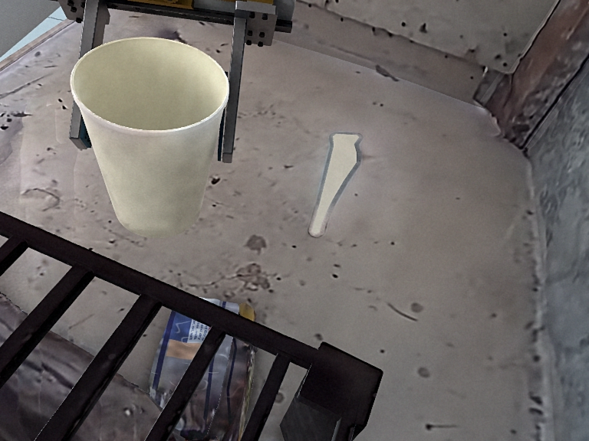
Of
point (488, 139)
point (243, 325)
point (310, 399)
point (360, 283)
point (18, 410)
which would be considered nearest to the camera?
point (310, 399)

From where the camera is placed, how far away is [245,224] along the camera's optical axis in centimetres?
53.4

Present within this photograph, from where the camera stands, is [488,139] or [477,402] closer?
[477,402]

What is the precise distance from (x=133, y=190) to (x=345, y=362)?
160 mm

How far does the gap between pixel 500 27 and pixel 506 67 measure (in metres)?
0.064

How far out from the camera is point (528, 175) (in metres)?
0.695

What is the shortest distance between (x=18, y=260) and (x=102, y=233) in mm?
76

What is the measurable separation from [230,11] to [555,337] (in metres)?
0.446

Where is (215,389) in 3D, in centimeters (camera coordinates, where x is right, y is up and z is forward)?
(-6.4, -13.7, 39.8)

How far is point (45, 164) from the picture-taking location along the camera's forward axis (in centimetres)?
53.2

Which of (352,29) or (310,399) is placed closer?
(310,399)

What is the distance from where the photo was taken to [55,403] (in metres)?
0.334

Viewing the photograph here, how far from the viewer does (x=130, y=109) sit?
322 millimetres

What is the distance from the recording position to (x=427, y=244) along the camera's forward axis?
22.42 inches

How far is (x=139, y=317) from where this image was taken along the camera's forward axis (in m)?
0.281

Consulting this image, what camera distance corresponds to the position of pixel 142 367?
41.2 centimetres

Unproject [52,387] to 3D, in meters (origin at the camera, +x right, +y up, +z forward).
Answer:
(-0.168, -0.117, 0.343)
